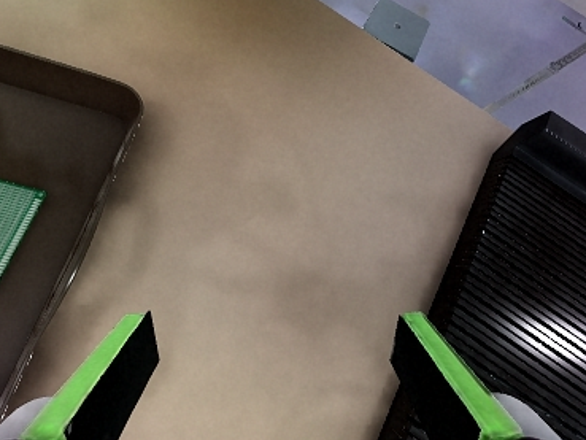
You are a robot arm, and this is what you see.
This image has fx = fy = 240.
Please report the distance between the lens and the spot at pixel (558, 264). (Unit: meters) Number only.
0.250
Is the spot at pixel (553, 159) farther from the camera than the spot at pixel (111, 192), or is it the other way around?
spot at pixel (553, 159)
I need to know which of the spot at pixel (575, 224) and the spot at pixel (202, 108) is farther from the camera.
spot at pixel (575, 224)
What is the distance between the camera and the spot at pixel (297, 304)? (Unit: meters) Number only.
0.211
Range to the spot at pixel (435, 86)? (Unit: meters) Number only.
0.304
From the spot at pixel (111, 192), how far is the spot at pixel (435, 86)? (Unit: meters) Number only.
0.375
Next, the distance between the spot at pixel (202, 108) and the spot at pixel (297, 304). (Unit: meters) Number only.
0.206
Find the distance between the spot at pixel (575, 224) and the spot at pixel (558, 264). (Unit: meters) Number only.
0.053
